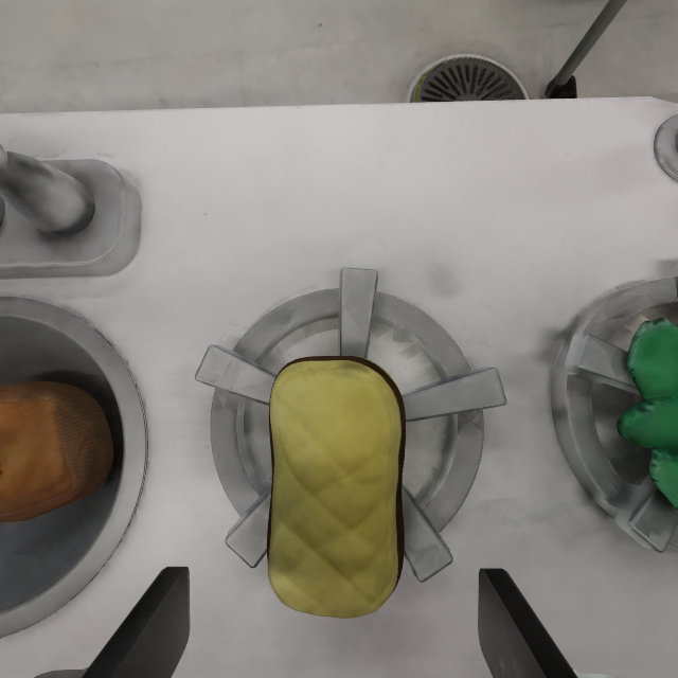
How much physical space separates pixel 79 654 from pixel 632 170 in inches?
14.79

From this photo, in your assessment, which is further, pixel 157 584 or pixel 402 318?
pixel 402 318

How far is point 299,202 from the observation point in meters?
0.199

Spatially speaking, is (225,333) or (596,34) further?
(596,34)

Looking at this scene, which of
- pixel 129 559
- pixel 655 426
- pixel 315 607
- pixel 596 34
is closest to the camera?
pixel 315 607

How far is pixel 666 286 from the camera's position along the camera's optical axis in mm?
181

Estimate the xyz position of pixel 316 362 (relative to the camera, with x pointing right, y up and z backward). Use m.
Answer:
(-0.008, -0.009, -0.131)

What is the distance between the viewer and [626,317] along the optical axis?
7.03 inches

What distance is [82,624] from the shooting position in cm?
16.9

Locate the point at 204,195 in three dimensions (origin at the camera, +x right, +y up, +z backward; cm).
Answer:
(-7.4, 8.0, -19.9)

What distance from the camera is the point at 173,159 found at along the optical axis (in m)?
0.202

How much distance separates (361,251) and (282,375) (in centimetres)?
9.6

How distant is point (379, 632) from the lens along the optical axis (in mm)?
169

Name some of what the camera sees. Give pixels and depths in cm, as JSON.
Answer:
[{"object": "yellow plushy", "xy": [314, 524], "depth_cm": 11.4}]

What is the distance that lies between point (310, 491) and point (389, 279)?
118 millimetres

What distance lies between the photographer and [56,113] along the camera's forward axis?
0.206 meters

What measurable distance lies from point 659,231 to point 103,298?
0.303 meters

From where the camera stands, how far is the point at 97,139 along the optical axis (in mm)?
204
